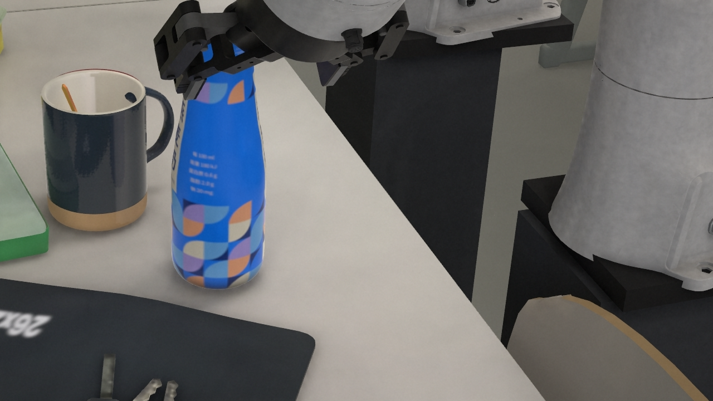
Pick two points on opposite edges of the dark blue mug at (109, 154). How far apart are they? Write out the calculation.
Physical size ≈ 12.5 cm
Edges: (105, 70), (114, 228)
Size in pixels = √((114 - 105)² + (228 - 70)²) = 158 px
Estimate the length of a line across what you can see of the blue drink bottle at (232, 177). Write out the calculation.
Physical size ≈ 6.7 cm
Edges: (171, 177), (266, 177)
Size in pixels = 266 - 171 = 95 px
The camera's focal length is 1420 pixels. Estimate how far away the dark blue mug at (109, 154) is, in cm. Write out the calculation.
Depth = focal length × physical size / size in pixels = 1420 × 12.5 / 158 = 112.3 cm
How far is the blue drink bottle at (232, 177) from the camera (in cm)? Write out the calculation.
Depth = focal length × physical size / size in pixels = 1420 × 6.7 / 95 = 100.1 cm
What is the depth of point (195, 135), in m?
0.975
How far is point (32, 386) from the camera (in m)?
0.911
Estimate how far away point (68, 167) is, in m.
1.065
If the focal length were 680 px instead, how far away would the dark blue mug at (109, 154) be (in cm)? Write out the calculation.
Depth = focal length × physical size / size in pixels = 680 × 12.5 / 158 = 53.8 cm
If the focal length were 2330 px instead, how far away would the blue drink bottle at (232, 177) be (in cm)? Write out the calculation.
Depth = focal length × physical size / size in pixels = 2330 × 6.7 / 95 = 164.3 cm
